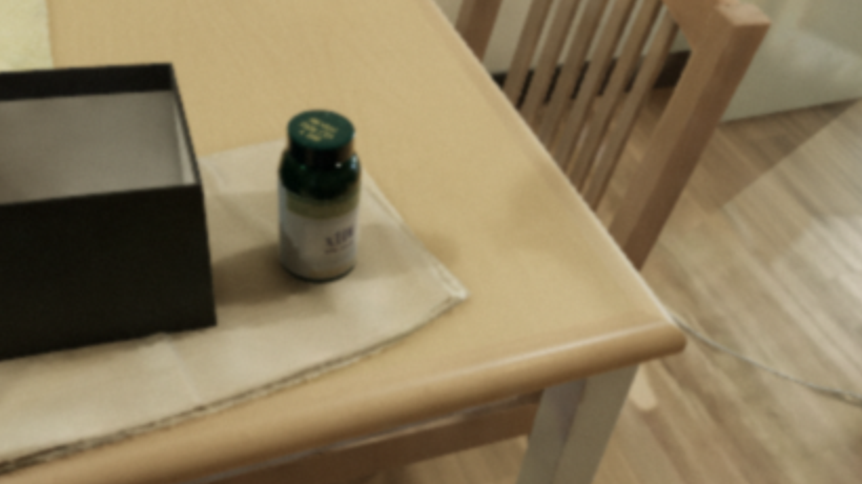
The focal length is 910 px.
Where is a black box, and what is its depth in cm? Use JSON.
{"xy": [99, 234], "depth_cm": 47.1}
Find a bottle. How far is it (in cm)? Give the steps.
Location: (333, 192)
Opposite edges: (277, 215), (359, 215)
Apparent size = 359 - 277 = 82 px
True size ~ 5.0 cm
Distance = focal length * true size / apparent size = 910 * 5.0 / 82 = 55.5 cm
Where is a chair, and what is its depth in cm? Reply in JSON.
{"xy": [682, 129], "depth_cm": 81.4}
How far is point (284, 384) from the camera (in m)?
0.529
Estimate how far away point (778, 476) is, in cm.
152.3
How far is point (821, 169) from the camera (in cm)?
222.1
